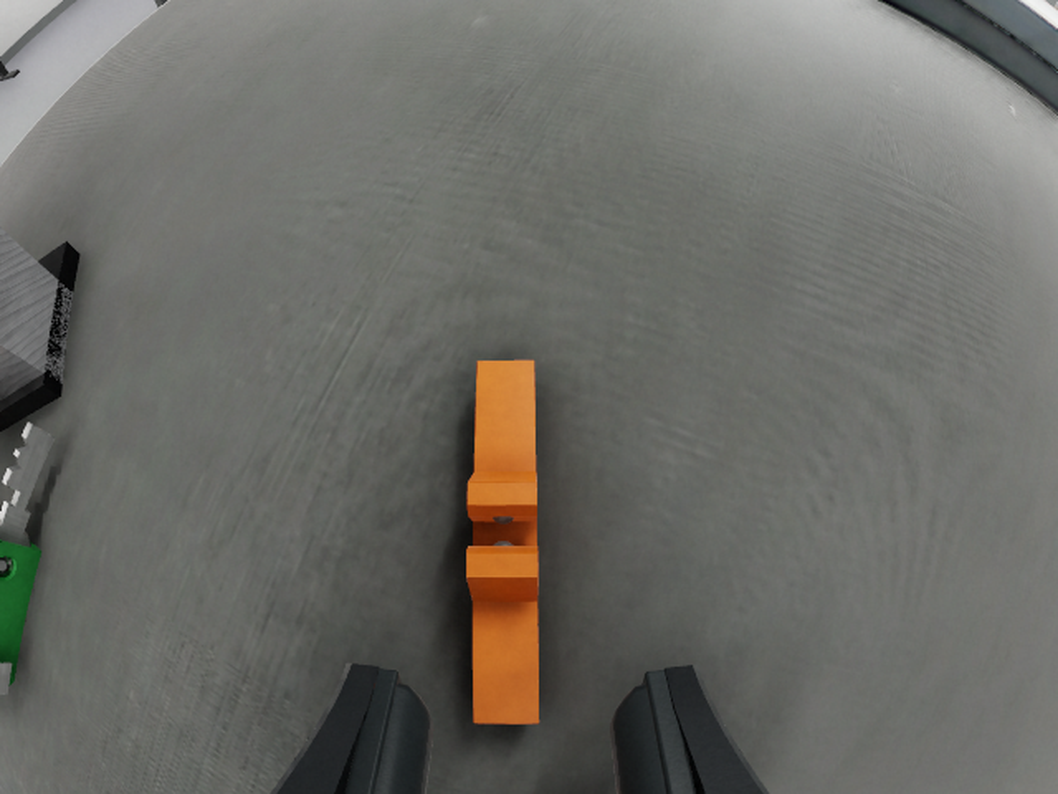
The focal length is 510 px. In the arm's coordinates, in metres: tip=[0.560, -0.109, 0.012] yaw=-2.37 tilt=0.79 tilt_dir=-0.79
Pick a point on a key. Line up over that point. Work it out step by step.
Key: at (19, 518)
Spot straight below the gripper: (523, 688)
Error right in the image: about -0.193 m
Error up in the image: about 0.026 m
Image right, in the arm's axes = (cos(yaw), sin(yaw)) = (cos(-2.37), sin(-2.37)) = (-0.717, -0.697)
Image up, in the arm's axes = (-sin(yaw), cos(yaw)) = (0.697, -0.717)
Move = error right * image right + error up * image up = -0.193 * (-0.717, -0.697) + 0.026 * (0.697, -0.717) = (0.157, 0.116) m
Target = tip + move = (0.560, -0.109) + (0.157, 0.116) = (0.717, 0.007) m
Length of the move = sqrt(0.157^2 + 0.116^2) = 0.195 m
Lined up before the move (within 0.02 m)? 0.195 >= 0.02, so no
